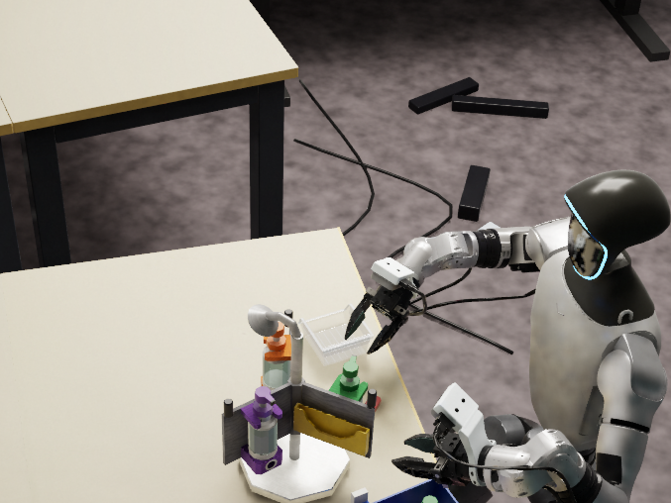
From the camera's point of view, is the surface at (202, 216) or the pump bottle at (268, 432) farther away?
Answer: It would be the surface at (202, 216).
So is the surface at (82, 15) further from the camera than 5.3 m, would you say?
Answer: No.
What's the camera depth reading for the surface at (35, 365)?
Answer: 2.16 m, roughly.
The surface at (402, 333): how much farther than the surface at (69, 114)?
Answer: It's 0.68 m deeper.
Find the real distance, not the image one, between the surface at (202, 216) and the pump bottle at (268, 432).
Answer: roughly 1.90 m
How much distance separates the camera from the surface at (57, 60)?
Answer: Its depth is about 2.83 m.
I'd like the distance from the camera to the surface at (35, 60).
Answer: It's about 2.83 m away.
